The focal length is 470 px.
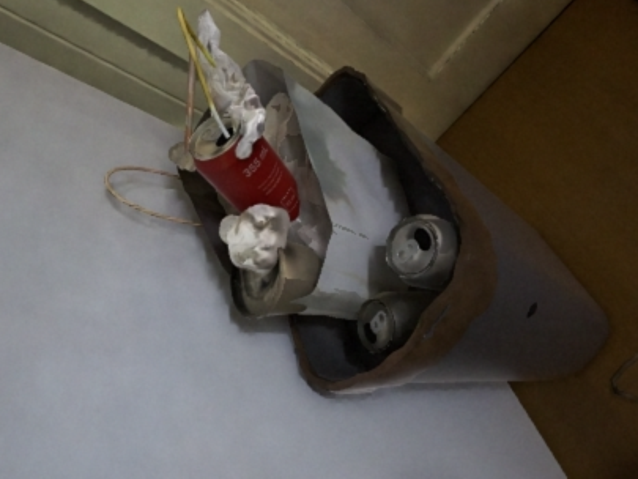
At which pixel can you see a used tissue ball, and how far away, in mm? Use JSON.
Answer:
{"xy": [244, 241], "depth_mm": 408}

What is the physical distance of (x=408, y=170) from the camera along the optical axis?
1.878 feet

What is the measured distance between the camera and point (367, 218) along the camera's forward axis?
475mm

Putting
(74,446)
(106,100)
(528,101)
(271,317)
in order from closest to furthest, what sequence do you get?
(74,446) → (271,317) → (106,100) → (528,101)

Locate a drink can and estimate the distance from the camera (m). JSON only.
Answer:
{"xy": [437, 252], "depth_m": 0.387}

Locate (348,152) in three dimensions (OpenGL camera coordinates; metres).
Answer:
(0.034, 0.095, -0.506)

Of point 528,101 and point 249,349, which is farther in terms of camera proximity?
point 528,101

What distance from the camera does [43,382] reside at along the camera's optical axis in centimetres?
33.3

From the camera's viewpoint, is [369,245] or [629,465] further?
[629,465]

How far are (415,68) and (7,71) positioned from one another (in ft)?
2.363

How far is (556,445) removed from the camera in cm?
77.5

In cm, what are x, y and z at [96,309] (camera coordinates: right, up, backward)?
(-17.5, -5.6, -39.9)

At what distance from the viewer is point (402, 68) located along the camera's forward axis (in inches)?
38.16

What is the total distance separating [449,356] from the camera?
45.9cm

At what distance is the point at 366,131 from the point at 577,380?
560mm

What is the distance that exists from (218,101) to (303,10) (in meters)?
0.475

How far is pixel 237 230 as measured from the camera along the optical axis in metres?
0.410

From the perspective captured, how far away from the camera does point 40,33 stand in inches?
25.17

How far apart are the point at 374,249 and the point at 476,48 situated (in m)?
0.731
